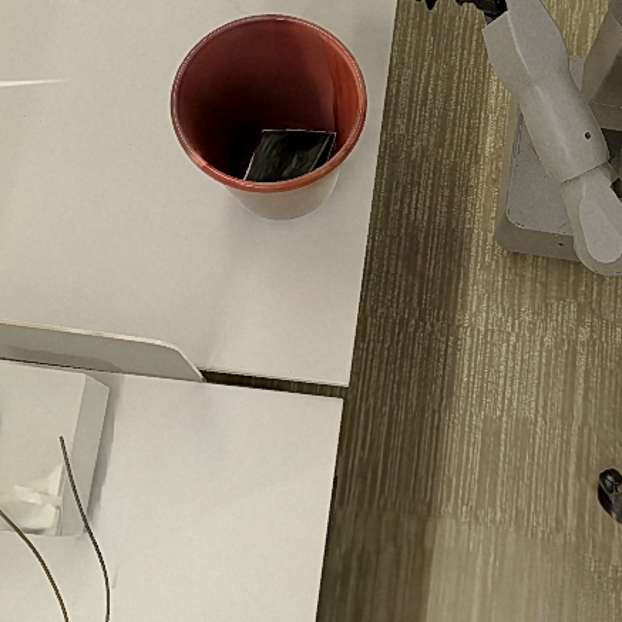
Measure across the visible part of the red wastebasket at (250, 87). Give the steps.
Physical size ~ 31.0 cm
Endpoints: (198, 42), (341, 166)
Size in pixels = sqrt((341 - 198)**2 + (166 - 42)**2) = 189 px
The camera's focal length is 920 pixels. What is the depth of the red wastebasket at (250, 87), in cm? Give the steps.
Depth = focal length * physical size / size in pixels = 920 * 31.0 / 189 = 150.9 cm
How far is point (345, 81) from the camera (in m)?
1.519
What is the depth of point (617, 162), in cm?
234.6
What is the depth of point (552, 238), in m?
2.314
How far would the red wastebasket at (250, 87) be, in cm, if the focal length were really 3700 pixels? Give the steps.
Depth = focal length * physical size / size in pixels = 3700 * 31.0 / 189 = 606.9 cm
